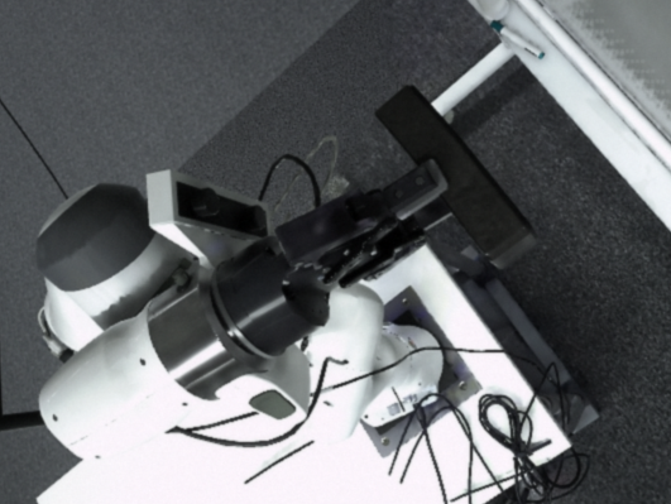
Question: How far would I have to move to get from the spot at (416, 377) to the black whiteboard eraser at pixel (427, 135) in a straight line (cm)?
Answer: Around 93.8 cm

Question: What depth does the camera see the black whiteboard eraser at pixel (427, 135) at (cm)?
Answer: Around 43.9 cm

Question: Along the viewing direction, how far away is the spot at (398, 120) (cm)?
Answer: Around 44.7 cm

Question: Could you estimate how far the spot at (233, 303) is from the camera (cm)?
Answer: Around 46.8 cm

